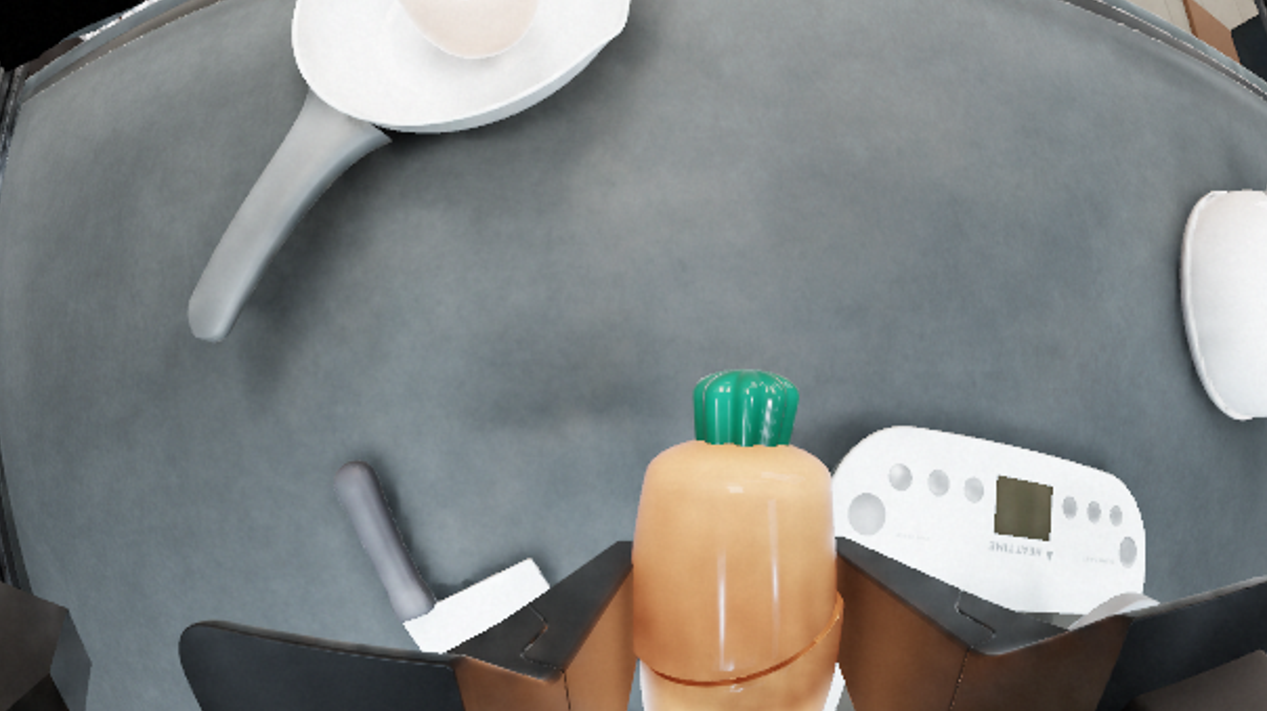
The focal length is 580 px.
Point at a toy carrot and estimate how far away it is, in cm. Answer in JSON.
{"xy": [747, 565], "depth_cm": 7.9}
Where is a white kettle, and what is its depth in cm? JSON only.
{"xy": [1242, 317], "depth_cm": 17.3}
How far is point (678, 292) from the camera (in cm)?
18.3
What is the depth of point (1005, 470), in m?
0.177
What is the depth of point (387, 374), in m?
0.175
